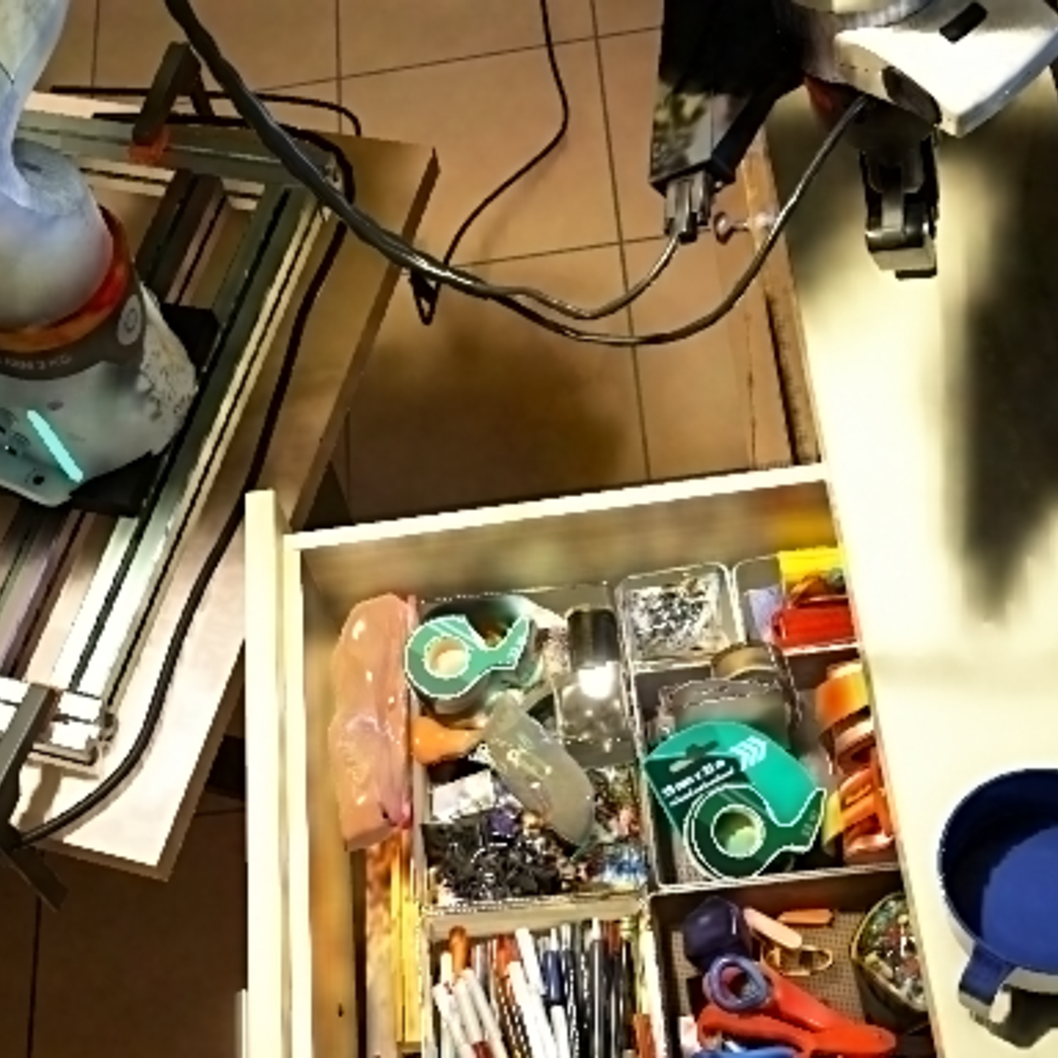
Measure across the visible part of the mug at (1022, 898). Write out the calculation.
Actual span ≈ 10.9 cm
Edges: (1022, 769), (1022, 989)
Apparent span = 989 − 769 = 220 px
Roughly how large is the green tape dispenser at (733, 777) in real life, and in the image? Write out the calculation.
Actual span ≈ 9.6 cm
Edges: (705, 724), (776, 856)
Apparent span = √((776 − 705)² + (856 − 724)²) = 150 px
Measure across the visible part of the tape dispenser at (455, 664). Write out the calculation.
Actual span ≈ 8.3 cm
Edges: (402, 664), (528, 664)
Apparent span = 528 − 402 = 126 px
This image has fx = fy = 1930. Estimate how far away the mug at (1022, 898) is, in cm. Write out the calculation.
Distance = focal length × actual span ÷ apparent span = 1930 × 10.9 ÷ 220 = 95.6 cm
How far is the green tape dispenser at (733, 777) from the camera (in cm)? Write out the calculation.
Distance = focal length × actual span ÷ apparent span = 1930 × 9.6 ÷ 150 = 123.5 cm
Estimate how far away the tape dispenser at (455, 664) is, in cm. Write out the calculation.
Distance = focal length × actual span ÷ apparent span = 1930 × 8.3 ÷ 126 = 127.1 cm
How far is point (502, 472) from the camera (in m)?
2.300
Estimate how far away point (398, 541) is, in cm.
127.2
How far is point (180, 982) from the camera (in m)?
2.051
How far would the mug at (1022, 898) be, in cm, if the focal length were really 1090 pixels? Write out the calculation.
Distance = focal length × actual span ÷ apparent span = 1090 × 10.9 ÷ 220 = 54.0 cm
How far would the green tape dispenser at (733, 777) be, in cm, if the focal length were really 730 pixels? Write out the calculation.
Distance = focal length × actual span ÷ apparent span = 730 × 9.6 ÷ 150 = 46.7 cm
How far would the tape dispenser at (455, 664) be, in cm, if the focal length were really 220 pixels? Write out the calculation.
Distance = focal length × actual span ÷ apparent span = 220 × 8.3 ÷ 126 = 14.5 cm
